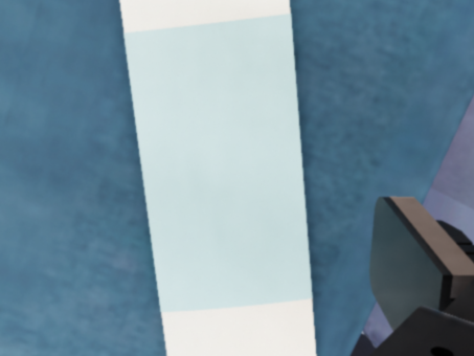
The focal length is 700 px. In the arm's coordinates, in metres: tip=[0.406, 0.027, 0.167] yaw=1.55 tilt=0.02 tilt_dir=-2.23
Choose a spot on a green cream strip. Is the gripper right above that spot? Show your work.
Green cream strip: pixel (242, 79)
Where the gripper would land: (177, 88)
Error right in the image: about 0.027 m
Error up in the image: about 0.005 m
Image right, in the arm's axes = (cos(yaw), sin(yaw)) = (cos(1.55), sin(1.55)) = (0.021, 1.000)
Image up, in the arm's axes = (-sin(yaw), cos(yaw)) = (-1.000, 0.021)
Move = error right * image right + error up * image up = 0.027 * (0.021, 1.000) + 0.005 * (-1.000, 0.021) = (-0.004, 0.027) m
Target = tip + move = (0.406, 0.027) + (-0.004, 0.027) = (0.402, 0.054) m
Length of the move = sqrt((-0.004)^2 + 0.027^2) = 0.027 m
Lined up (within 0.02 m)? 0.027 >= 0.02, so no
